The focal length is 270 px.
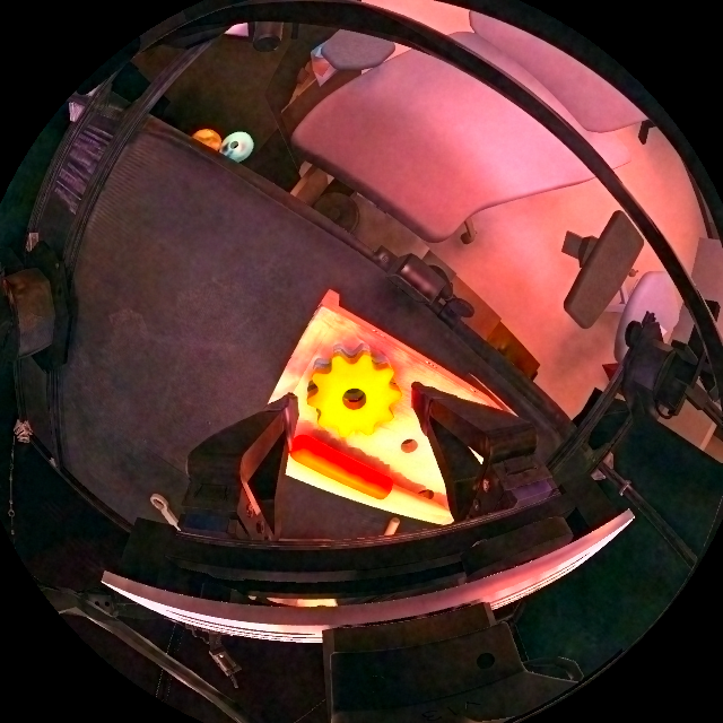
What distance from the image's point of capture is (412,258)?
222 mm

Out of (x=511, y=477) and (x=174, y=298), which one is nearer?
(x=511, y=477)

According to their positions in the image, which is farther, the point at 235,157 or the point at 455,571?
the point at 235,157

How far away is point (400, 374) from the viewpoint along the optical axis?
170 millimetres

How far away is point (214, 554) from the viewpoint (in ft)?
0.164

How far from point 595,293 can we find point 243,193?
1.792ft

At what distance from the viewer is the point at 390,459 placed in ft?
0.631

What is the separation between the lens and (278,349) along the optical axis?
290mm

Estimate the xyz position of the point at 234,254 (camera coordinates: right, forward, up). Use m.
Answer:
(-0.135, 0.251, 0.113)

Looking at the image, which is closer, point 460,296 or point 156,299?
point 156,299

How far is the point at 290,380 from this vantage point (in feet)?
0.545

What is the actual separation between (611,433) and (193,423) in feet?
2.765

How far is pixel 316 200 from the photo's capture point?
0.639m

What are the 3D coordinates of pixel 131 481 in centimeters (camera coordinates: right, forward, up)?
(-43.4, 34.6, -22.7)

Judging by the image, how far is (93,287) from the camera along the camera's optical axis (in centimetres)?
23.6

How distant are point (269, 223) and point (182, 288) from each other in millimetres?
125

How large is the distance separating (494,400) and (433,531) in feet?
0.732
